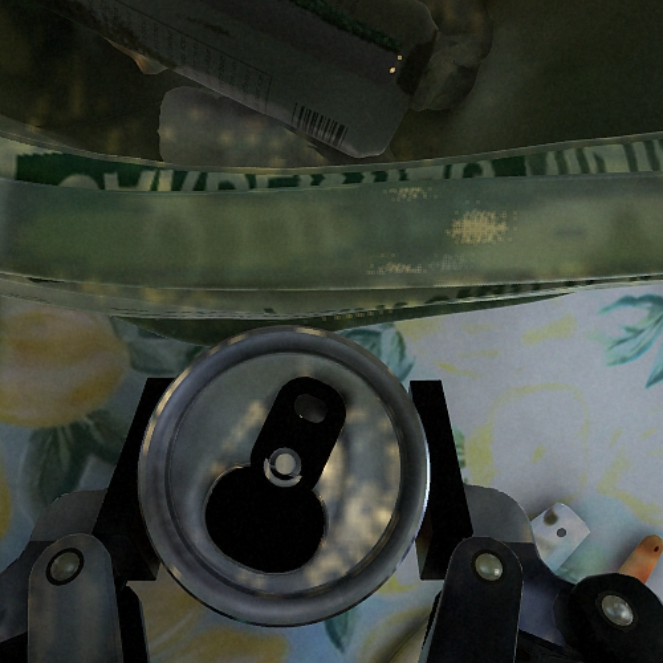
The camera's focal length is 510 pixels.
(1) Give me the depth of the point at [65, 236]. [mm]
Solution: 47
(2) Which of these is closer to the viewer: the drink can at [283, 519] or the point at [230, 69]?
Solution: drink can at [283, 519]
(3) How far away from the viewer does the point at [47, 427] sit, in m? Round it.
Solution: 0.25
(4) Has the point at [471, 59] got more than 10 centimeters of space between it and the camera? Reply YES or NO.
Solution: YES.
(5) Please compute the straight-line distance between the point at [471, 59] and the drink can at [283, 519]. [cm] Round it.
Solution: 20
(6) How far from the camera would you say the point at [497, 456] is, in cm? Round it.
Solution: 27
